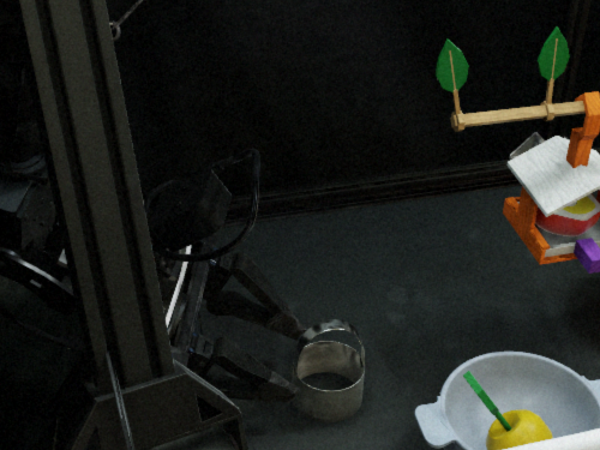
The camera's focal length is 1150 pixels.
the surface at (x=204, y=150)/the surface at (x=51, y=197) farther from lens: surface at (x=204, y=150)
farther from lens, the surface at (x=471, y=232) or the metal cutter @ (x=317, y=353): surface at (x=471, y=232)
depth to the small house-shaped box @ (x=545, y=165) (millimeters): 873
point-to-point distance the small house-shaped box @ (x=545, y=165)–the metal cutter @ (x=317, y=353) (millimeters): 230
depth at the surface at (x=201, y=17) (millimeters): 963
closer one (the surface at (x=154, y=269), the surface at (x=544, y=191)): surface at (x=154, y=269)
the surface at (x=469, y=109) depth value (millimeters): 1101
